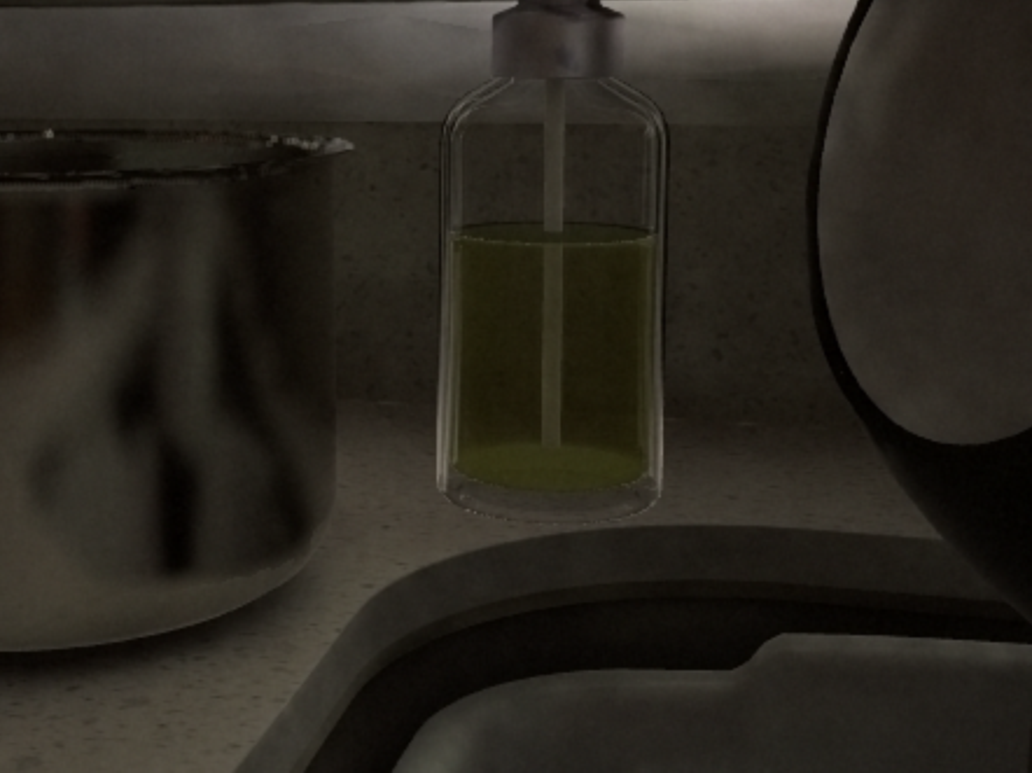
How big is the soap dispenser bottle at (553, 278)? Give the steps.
Physical size: about 12.5 cm
Endpoints: (551, 522), (555, 79)
Size in pixels = sqrt((555 - 551)^2 + (522 - 79)^2) = 443 px
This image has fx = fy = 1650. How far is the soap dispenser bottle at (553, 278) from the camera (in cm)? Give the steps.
Depth = focal length * physical size / size in pixels = 1650 * 12.5 / 443 = 46.6 cm
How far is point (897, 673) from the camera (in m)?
0.431
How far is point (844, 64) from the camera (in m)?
0.192
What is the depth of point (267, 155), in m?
0.477
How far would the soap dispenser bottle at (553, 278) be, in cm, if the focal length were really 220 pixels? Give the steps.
Depth = focal length * physical size / size in pixels = 220 * 12.5 / 443 = 6.2 cm
